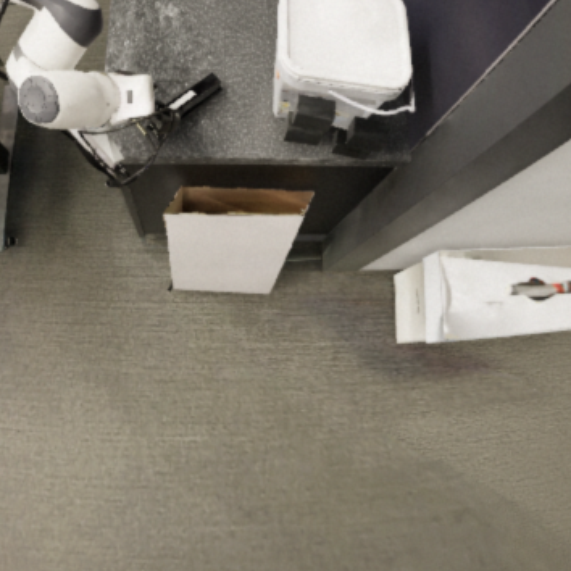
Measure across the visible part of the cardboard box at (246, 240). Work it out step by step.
Real span ≈ 30.7 cm
Endpoints: (167, 237), (291, 242)
Apparent span = √((291 - 167)² + (242 - 237)²) = 124 px
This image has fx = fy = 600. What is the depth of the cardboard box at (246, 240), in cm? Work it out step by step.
Distance from the camera = focal length × real span / apparent span = 600 × 30.7 / 124 = 148.5 cm
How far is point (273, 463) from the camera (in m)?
1.80
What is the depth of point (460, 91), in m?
0.91
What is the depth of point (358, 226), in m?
1.53
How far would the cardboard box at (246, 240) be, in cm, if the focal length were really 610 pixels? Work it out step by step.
Distance from the camera = focal length × real span / apparent span = 610 × 30.7 / 124 = 151.0 cm
